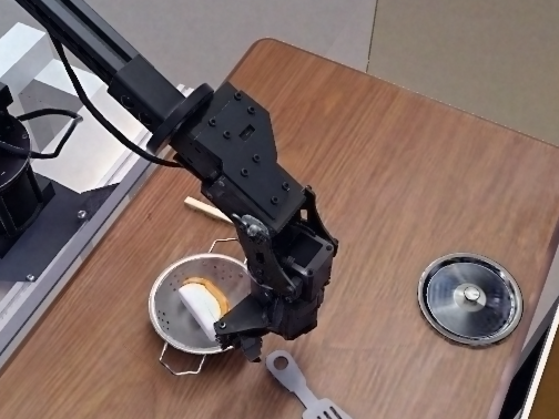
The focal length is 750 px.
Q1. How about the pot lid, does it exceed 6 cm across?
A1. yes

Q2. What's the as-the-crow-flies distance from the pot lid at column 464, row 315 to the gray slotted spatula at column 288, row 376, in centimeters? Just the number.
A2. 17.0

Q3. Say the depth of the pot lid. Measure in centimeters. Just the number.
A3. 68.2

